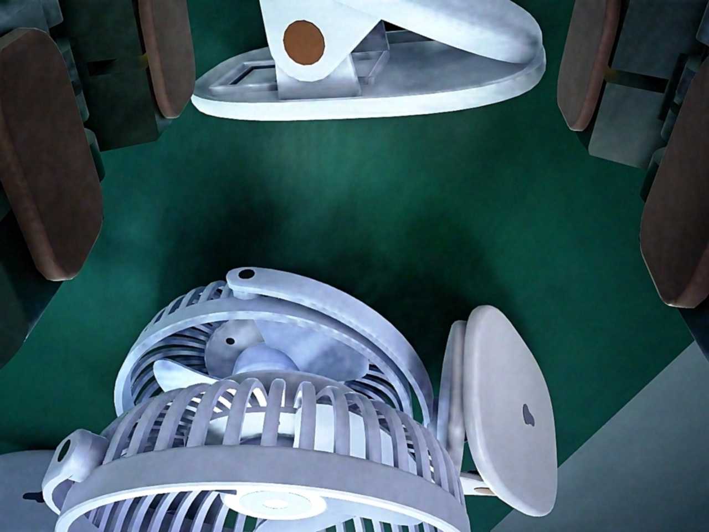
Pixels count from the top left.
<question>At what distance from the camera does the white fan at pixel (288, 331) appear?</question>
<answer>256mm</answer>
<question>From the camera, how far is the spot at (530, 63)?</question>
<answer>147mm</answer>
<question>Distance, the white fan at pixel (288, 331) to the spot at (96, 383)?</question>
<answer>146mm</answer>
